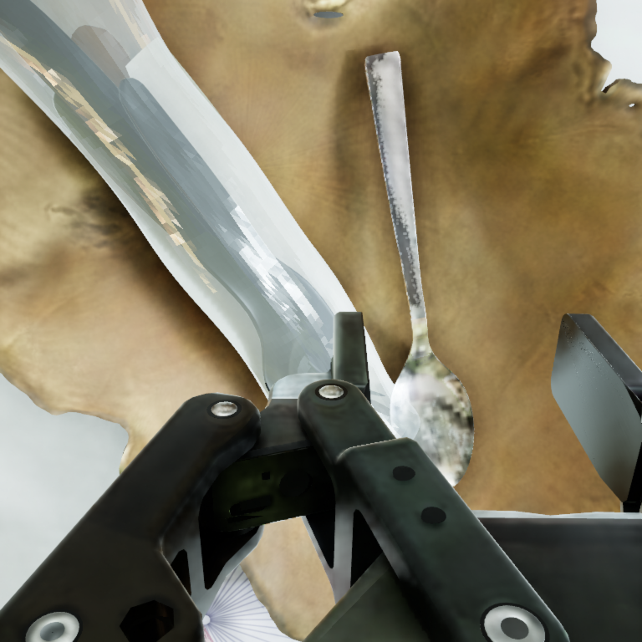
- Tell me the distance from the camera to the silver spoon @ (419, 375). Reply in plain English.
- I'd estimate 275 millimetres.
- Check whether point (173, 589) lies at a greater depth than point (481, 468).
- no
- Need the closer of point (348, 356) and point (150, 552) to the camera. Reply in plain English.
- It looks like point (150, 552) is nearer.
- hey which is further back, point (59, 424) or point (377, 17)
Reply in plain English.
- I think point (59, 424).
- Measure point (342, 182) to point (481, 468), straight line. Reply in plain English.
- approx 128 millimetres
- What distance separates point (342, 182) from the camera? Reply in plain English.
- Estimated at 253 millimetres.
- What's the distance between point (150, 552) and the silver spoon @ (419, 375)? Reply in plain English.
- Straight line: 199 millimetres.
